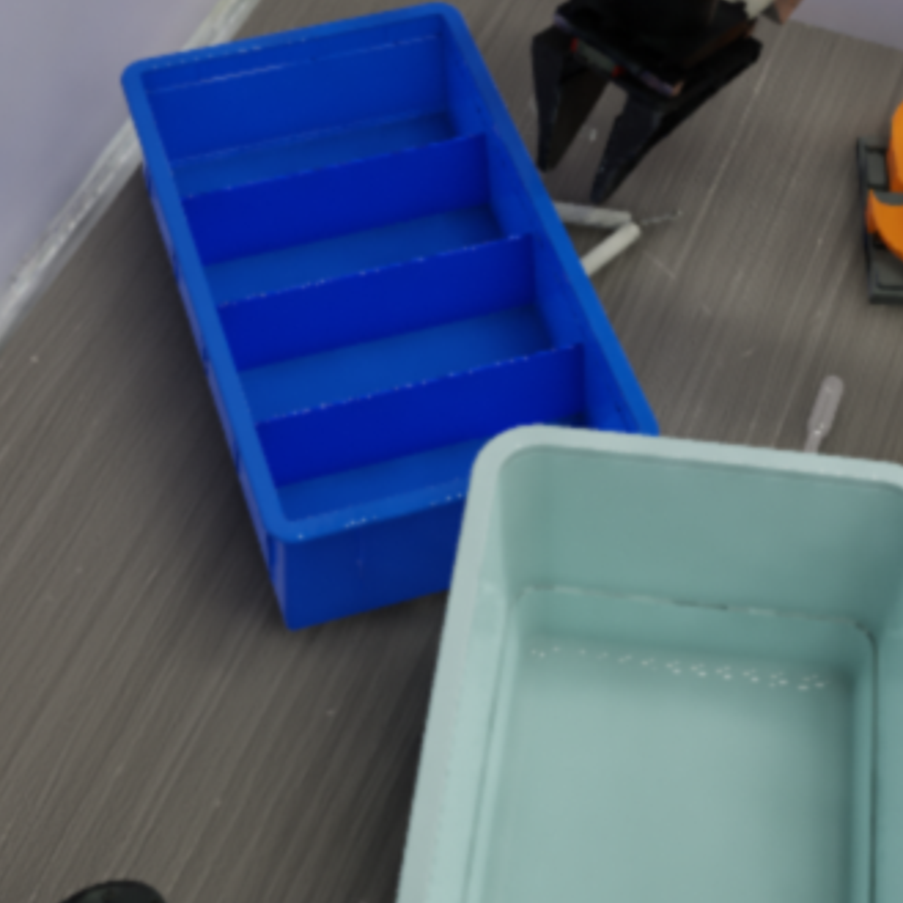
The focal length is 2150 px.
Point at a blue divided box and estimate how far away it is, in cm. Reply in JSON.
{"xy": [284, 171], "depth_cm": 126.3}
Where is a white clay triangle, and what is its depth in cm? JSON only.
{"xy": [588, 215], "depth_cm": 124.8}
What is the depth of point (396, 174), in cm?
121.0
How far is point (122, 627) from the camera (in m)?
1.06
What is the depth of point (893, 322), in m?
1.22
